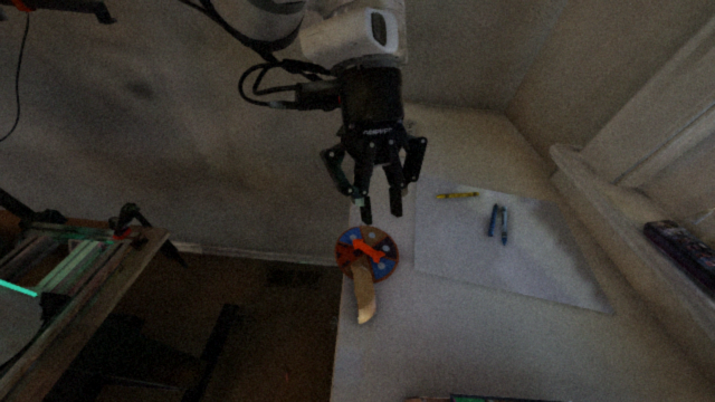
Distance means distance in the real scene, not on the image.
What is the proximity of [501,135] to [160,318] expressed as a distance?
174.4cm

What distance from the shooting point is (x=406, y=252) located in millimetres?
352

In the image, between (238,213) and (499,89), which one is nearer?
(499,89)

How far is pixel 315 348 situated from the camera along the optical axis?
1168 mm

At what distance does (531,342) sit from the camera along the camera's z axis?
0.281 metres

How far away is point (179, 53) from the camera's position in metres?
0.669

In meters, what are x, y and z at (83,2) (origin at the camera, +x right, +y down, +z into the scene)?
(-0.551, -0.398, 0.457)

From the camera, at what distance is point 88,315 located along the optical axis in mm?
498

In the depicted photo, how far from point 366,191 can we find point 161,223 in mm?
1562

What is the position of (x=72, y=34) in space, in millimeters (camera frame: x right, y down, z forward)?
(-815, -477, 649)

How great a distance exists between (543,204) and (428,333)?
1.196ft

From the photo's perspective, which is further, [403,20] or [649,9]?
[649,9]

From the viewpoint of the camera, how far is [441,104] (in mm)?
734

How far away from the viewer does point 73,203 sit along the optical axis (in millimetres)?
1229

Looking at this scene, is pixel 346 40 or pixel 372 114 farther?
pixel 372 114

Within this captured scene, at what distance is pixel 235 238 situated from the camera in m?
1.393

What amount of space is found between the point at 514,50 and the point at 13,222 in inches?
57.35

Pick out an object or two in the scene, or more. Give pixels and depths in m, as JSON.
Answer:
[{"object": "round colourful disc", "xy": [381, 254], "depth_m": 0.336}, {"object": "black remote", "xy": [687, 242], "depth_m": 0.291}, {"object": "white paper sheet", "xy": [541, 239], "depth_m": 0.391}]
